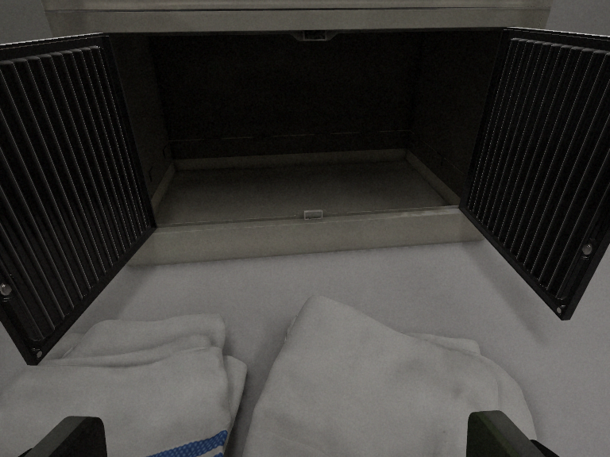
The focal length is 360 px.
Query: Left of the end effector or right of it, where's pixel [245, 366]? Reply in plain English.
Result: The lateral correction needed for pixel [245, 366] is to the left.
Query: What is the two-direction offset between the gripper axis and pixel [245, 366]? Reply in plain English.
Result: To line the gripper up with pixel [245, 366] in its own frame, it should move 4.6 cm to the left and 8.8 cm down.
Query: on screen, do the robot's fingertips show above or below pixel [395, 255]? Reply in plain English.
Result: In the picture, the robot's fingertips are below pixel [395, 255].
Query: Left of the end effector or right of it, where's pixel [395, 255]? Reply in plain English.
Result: The lateral correction needed for pixel [395, 255] is to the right.
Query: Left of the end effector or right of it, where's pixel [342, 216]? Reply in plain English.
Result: The lateral correction needed for pixel [342, 216] is to the right.
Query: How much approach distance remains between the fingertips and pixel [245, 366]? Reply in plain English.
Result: The forward distance from the fingertips along the gripper's pointing direction to pixel [245, 366] is 19.5 cm.
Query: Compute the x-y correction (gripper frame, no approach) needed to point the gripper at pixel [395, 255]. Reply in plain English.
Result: The sideways and vertical offset from the gripper's axis to pixel [395, 255] is 11.8 cm to the right and 2.4 cm down.
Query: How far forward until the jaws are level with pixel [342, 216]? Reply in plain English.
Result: Measured along the approach axis, the fingertips are short of pixel [342, 216] by 35.7 cm.
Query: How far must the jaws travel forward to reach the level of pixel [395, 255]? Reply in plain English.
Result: The along-axis distance from the fingertips to pixel [395, 255] works out to 35.9 cm.
